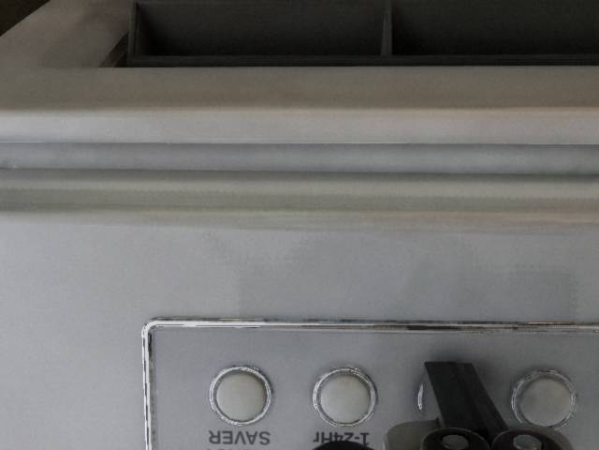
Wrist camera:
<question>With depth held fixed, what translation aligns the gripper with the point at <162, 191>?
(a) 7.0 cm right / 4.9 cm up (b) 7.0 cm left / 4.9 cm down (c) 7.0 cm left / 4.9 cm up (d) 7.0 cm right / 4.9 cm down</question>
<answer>c</answer>
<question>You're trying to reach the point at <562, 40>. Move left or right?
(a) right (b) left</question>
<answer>a</answer>
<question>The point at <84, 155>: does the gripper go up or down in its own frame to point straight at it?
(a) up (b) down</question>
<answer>a</answer>
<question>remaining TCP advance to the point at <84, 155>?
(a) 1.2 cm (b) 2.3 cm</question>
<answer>b</answer>
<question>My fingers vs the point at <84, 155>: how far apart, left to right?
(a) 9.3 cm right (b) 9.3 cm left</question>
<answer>b</answer>
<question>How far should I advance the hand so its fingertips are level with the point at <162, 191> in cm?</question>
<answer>1.3 cm</answer>
